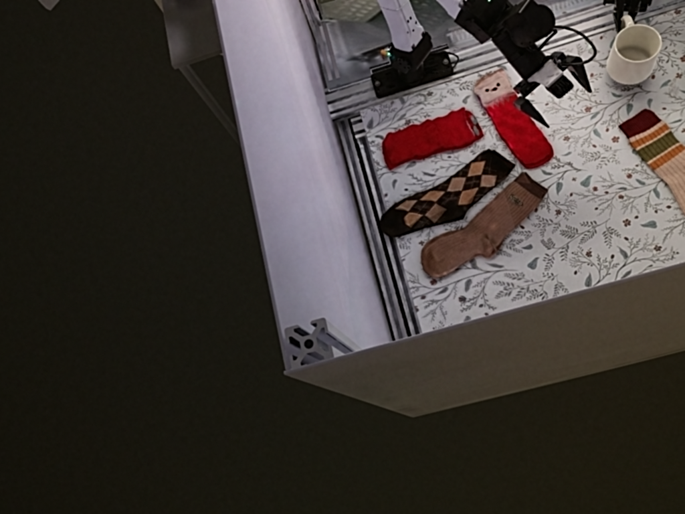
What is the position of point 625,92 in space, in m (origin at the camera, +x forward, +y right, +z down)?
(1.368, 0.658, -0.383)

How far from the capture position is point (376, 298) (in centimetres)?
130.0

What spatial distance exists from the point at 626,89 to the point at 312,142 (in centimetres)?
85.7

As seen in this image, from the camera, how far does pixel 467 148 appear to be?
1.406 metres

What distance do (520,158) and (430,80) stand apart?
306 millimetres

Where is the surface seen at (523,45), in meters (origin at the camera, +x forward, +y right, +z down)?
(1.076, 0.331, -0.387)

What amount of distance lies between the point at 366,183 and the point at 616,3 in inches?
27.42

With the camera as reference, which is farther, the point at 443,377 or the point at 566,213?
the point at 566,213

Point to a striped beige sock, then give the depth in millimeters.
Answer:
(644, 129), 1324 millimeters

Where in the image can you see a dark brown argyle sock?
(446, 201)

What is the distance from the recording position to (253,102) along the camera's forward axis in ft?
1.766

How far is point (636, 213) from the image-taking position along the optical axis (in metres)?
1.284

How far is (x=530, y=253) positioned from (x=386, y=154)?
16.15 inches

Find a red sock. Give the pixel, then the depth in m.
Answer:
[524, 130], 1.376 m

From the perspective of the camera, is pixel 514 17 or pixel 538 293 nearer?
pixel 514 17

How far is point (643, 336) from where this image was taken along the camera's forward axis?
740mm

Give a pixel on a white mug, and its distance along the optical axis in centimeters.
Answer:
(628,66), 127.8 centimeters

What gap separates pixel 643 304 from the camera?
1.569ft

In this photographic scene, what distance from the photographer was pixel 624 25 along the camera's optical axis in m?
1.338

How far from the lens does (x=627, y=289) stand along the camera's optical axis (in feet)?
1.286

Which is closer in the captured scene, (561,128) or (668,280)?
(668,280)
